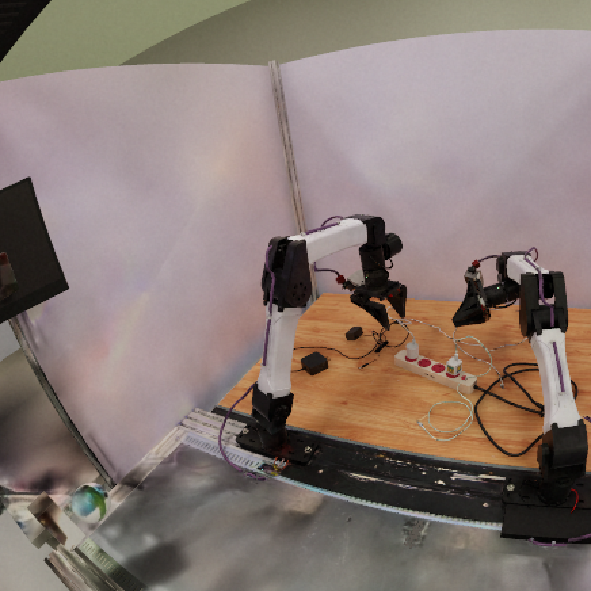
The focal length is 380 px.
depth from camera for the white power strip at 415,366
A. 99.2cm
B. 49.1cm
A
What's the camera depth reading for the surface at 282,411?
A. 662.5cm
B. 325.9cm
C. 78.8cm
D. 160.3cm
C
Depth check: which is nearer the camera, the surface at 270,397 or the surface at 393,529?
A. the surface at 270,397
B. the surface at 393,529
B
